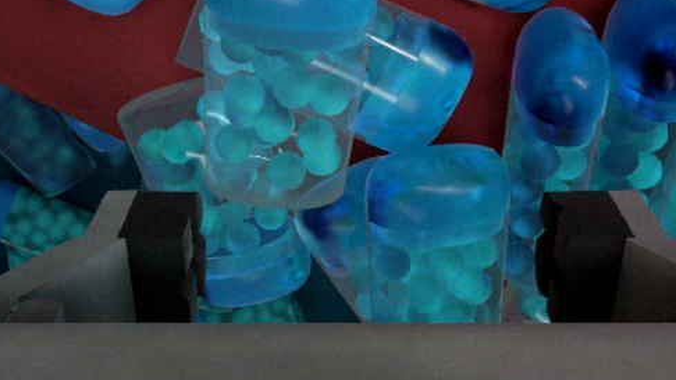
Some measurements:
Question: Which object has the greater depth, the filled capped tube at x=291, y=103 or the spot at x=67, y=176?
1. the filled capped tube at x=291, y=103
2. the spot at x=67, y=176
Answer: 2

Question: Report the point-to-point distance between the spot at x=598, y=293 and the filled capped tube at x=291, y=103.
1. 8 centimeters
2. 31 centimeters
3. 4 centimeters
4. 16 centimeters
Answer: 1

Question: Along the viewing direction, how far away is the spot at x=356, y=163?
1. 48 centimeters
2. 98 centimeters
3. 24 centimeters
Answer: 3

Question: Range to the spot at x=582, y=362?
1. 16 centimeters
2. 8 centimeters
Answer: 2

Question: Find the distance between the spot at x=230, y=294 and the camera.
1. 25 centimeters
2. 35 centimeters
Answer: 1

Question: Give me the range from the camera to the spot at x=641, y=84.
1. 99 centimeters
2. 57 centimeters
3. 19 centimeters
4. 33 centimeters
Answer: 3

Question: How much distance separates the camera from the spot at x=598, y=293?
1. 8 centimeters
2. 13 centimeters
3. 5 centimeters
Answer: 2

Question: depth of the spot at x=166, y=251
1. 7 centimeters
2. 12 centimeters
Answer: 2

